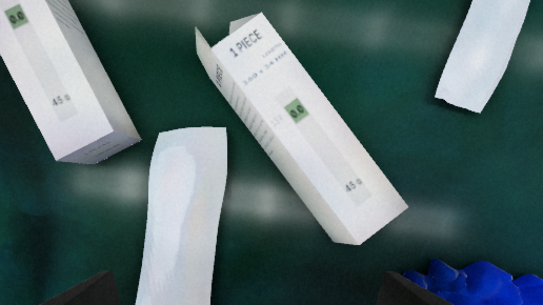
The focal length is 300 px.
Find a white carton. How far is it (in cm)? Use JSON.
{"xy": [22, 16], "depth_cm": 19.8}
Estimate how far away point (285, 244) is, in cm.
24.0
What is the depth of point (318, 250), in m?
0.241
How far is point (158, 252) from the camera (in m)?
0.216
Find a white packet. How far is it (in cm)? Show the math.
Position in the image: (181, 171)
Endpoints: (144, 247), (214, 255)
Span in pixels = sqrt((214 - 144)**2 + (255 - 247)**2) = 70 px
Real span ~ 5.2 cm
Distance from the camera = focal length * real span / span in pixels = 300 * 5.2 / 70 = 22.3 cm
